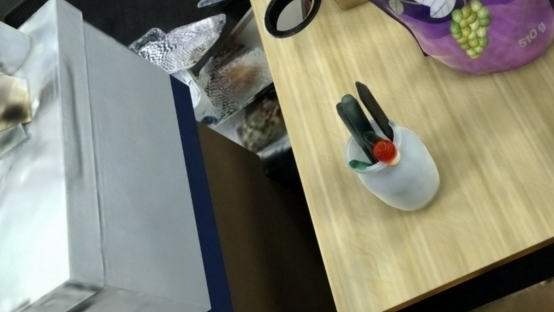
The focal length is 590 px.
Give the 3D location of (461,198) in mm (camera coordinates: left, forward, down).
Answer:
(-184, 582, 42)

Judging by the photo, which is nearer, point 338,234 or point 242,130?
point 338,234

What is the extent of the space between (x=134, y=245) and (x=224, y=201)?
0.334 metres

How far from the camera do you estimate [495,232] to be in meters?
0.549

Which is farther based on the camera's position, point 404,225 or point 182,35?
point 182,35

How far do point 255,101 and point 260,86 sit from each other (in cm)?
4.8

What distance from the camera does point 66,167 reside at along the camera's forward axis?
0.766 m

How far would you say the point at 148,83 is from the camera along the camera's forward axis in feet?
3.461

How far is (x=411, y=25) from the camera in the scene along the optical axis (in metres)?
0.598

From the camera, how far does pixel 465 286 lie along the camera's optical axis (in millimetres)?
1401

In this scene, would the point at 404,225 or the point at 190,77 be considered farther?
the point at 190,77

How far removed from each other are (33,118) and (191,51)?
1.959 feet

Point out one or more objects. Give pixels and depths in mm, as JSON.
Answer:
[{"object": "white mug", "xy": [1, 39], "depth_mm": 898}, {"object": "red glue pen", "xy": [389, 157], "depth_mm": 516}, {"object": "white jar", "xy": [416, 170], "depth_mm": 549}, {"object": "black pointed stick", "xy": [380, 119], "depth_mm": 527}]

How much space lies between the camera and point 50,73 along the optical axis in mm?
870

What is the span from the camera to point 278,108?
1403 millimetres

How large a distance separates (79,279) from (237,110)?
0.817 meters

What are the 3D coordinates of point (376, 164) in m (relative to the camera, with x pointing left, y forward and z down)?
(-0.090, 0.527, 0.008)

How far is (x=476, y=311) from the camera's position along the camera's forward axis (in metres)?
0.664
